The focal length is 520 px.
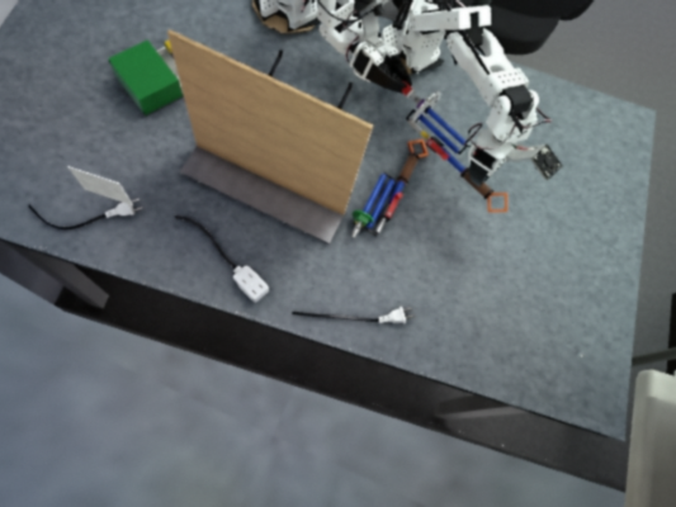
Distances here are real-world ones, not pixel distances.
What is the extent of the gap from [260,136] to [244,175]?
12.3cm

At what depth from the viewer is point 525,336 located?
2.636 feet

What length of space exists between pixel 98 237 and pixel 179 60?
11.79 inches

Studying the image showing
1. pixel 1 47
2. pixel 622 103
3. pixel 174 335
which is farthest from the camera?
pixel 174 335

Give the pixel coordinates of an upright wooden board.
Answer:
[302,165]

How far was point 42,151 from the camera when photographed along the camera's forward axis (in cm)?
81.0

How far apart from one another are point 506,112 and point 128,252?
565 mm

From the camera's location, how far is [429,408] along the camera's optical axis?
58.44 inches

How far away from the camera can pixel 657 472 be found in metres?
0.483

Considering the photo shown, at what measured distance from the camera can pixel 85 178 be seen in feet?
1.383

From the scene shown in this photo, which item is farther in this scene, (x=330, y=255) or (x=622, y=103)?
(x=622, y=103)

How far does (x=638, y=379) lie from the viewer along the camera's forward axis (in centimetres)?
53.0

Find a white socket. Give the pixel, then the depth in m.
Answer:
(244,282), 0.770 m

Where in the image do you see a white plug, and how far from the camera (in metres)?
(128, 208), 0.779 metres

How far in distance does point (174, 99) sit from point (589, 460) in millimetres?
1451

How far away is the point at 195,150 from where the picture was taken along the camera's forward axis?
2.730ft

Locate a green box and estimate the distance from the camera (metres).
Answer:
[135,67], 0.825 metres

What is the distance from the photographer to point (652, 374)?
1.692ft

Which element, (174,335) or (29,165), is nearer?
(29,165)

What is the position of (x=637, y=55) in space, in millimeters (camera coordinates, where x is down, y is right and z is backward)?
(-780, 1176, -2026)

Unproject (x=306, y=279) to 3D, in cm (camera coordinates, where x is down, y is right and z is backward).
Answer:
(3.9, -4.8, -79.2)
